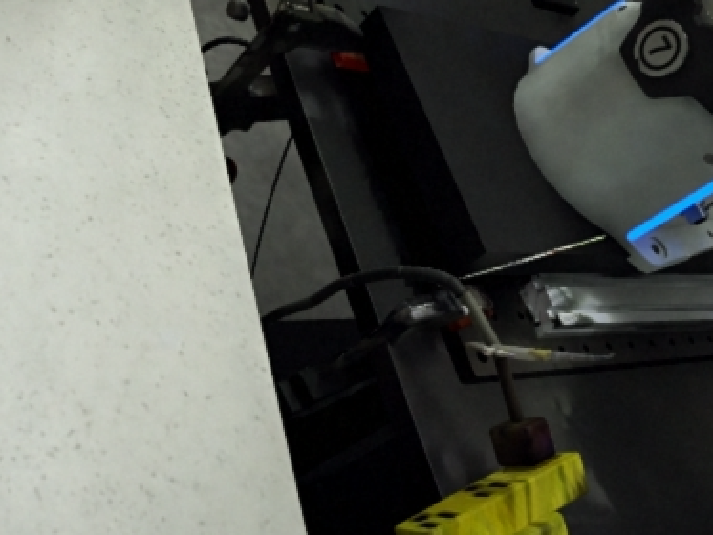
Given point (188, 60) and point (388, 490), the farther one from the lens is point (388, 490).
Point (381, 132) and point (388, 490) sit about 0.81 metres from each other.
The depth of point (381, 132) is 0.63 metres.
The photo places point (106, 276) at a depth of 0.40 metres.
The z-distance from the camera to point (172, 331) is 0.41 metres.
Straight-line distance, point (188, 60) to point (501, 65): 0.27 metres.
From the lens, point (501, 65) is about 0.68 metres away.
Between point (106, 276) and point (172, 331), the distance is 0.04 metres.
